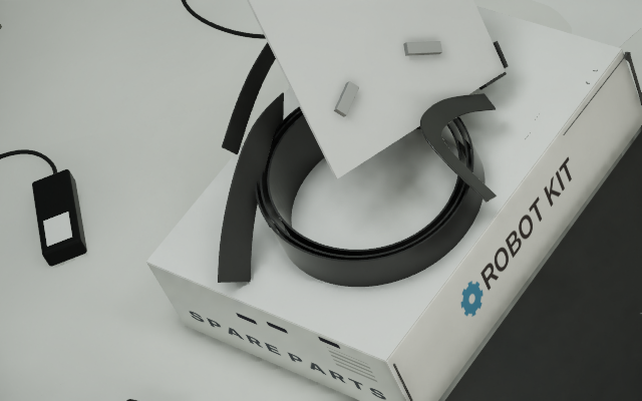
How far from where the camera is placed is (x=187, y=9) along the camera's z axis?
2.87 meters

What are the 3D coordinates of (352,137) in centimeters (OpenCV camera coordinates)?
(3.0, -6.0, 234.8)

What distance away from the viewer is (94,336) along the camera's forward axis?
2584mm

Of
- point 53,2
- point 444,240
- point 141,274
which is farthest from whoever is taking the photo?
point 53,2

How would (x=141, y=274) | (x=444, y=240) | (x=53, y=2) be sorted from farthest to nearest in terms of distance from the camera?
(x=53, y=2) → (x=141, y=274) → (x=444, y=240)

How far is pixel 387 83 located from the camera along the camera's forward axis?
2.38m

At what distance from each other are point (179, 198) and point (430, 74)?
0.40m

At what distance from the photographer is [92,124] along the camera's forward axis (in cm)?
280.3

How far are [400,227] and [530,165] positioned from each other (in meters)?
0.14

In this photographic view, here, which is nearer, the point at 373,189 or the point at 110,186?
the point at 373,189

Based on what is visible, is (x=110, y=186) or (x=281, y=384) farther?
(x=110, y=186)

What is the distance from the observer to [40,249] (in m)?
2.70

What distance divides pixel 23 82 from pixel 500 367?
31.98 inches

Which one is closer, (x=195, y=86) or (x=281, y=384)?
(x=281, y=384)

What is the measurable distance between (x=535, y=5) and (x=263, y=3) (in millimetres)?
455

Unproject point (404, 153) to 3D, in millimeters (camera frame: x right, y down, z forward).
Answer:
(84, -47, 2453)

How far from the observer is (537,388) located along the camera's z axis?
231.8cm

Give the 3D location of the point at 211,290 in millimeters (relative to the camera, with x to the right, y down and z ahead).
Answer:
(-109, 89, 2423)

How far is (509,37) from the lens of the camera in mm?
2512

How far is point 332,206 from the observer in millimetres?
2439

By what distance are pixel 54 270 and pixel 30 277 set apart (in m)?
0.03

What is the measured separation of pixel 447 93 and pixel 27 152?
0.61 metres

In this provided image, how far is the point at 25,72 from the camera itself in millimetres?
2902
